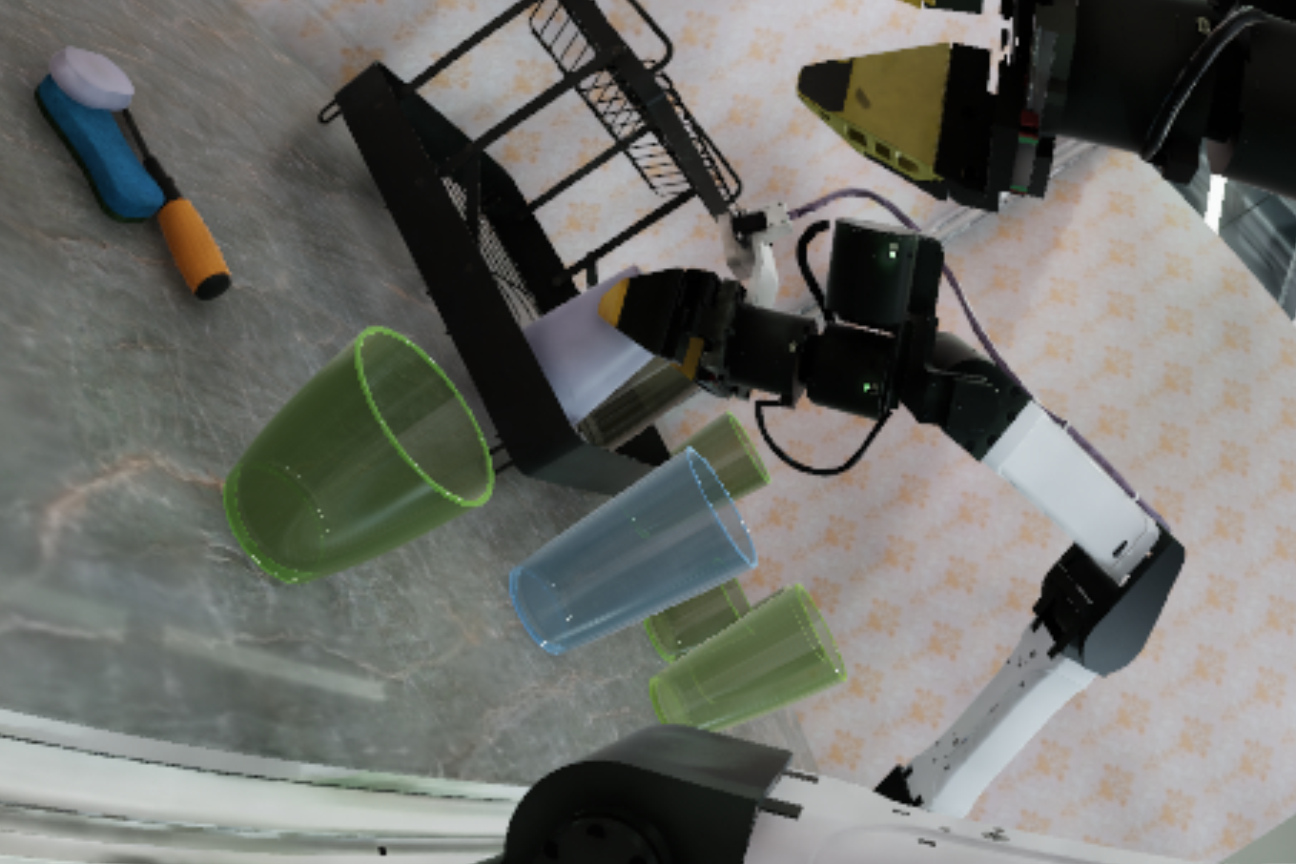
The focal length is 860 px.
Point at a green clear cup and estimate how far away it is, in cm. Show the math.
Location: (384, 413)
Endpoints: (226, 516), (463, 397)
Size in pixels = √((463 - 226)² + (516 - 397)²) = 265 px
Real size ≈ 11.5 cm
Depth = focal length × real size / size in pixels = 860 × 11.5 / 265 = 37.3 cm
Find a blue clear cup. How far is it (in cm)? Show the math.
Location: (562, 582)
Endpoints: (515, 610), (732, 502)
Size in pixels = √((732 - 515)² + (610 - 502)²) = 242 px
Real size ≈ 15.7 cm
Depth = focal length × real size / size in pixels = 860 × 15.7 / 242 = 55.8 cm
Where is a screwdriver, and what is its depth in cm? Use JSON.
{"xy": [207, 267], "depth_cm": 38.6}
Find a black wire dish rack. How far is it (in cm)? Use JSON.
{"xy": [484, 333], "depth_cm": 59.8}
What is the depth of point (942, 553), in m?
1.088
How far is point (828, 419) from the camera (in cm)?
124.7
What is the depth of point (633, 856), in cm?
19.9
